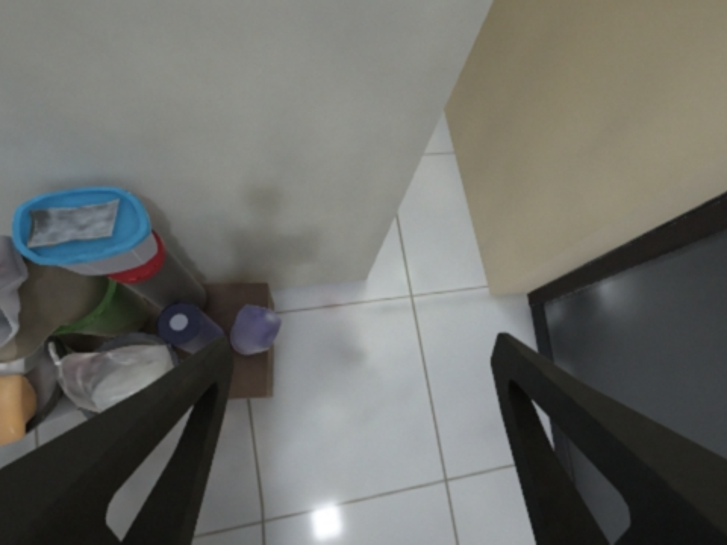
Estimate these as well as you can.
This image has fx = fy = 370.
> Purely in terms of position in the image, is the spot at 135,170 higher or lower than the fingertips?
higher
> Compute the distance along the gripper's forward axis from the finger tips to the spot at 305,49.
33.5 cm
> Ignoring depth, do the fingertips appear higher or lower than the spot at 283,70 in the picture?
lower
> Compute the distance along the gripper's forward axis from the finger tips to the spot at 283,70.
34.5 cm
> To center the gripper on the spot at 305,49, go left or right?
left
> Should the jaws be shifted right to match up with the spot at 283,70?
no
